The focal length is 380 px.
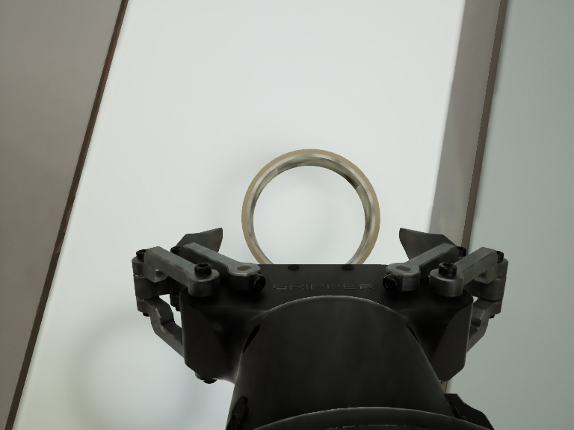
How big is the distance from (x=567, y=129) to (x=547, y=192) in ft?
0.154

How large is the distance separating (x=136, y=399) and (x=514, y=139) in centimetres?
30.4

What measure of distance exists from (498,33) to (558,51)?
42 mm

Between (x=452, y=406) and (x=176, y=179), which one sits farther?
(x=176, y=179)

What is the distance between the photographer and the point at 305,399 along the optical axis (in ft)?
0.203

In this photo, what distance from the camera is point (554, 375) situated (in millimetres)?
243

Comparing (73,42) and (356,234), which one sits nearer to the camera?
(356,234)

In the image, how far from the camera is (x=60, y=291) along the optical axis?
254 millimetres

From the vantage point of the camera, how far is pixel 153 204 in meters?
0.260

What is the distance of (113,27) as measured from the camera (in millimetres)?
277

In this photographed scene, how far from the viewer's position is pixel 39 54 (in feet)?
0.903

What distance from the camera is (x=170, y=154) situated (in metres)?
0.264

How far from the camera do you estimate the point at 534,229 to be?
25.4cm

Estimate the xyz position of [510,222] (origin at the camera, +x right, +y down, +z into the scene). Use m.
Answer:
(0.149, 0.005, 0.255)

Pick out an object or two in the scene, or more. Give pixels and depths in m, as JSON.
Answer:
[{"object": "beige tape roll", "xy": [260, 181], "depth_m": 0.237}]

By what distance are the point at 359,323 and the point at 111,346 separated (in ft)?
0.723

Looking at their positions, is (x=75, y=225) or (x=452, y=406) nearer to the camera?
(x=452, y=406)

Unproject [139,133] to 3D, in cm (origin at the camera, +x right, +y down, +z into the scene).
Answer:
(-10.3, -5.7, 26.6)
